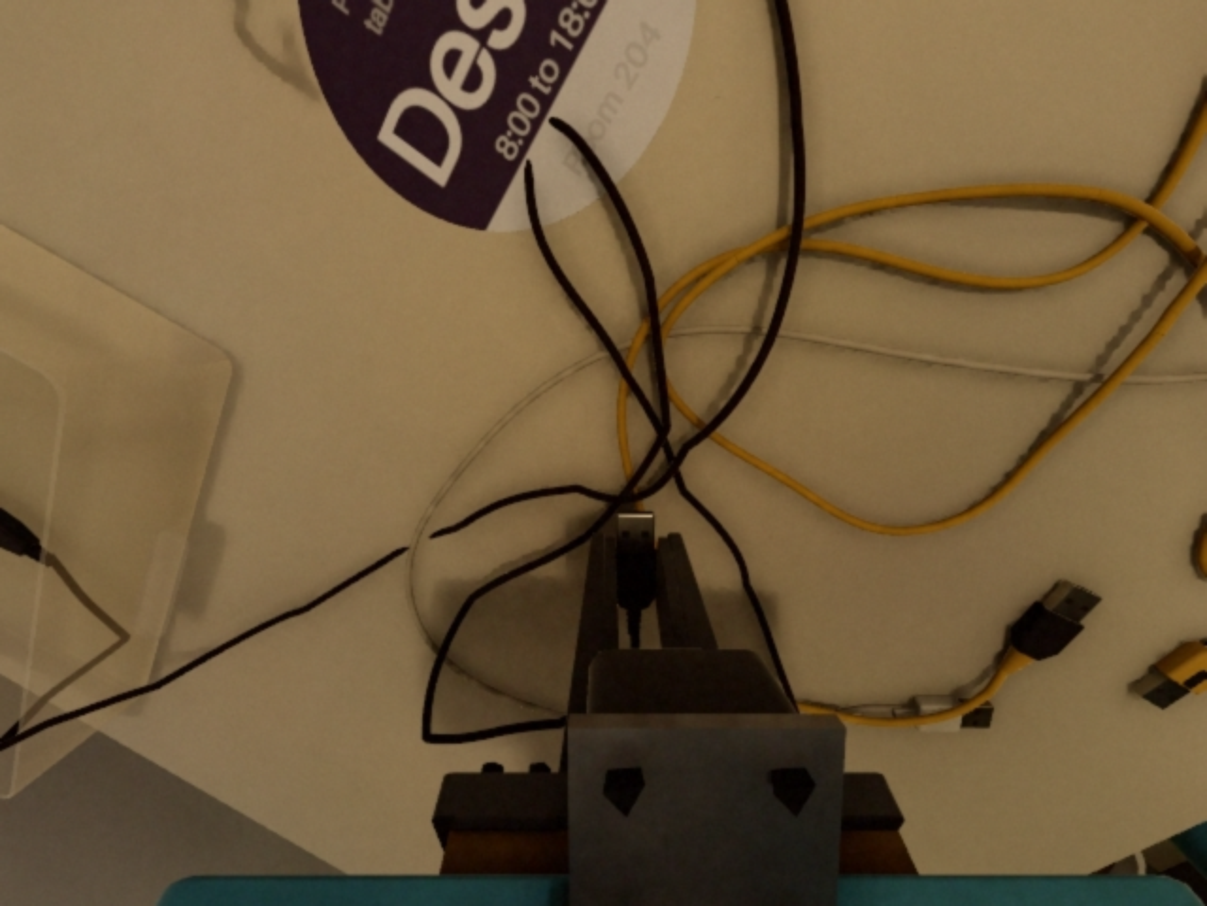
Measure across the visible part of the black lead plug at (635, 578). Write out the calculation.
True size ≈ 4.2 cm
Edge pixels: (635, 511), (635, 636)
Apparent size = 636 - 511 = 125 px
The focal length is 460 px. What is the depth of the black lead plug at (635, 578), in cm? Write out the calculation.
Distance = focal length · true size / apparent size = 460 · 4.2 / 125 = 15.5 cm
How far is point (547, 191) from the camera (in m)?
0.152
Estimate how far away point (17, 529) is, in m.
0.210
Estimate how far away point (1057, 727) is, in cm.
19.9
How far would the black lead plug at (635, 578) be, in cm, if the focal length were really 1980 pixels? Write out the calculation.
Distance = focal length · true size / apparent size = 1980 · 4.2 / 125 = 66.5 cm
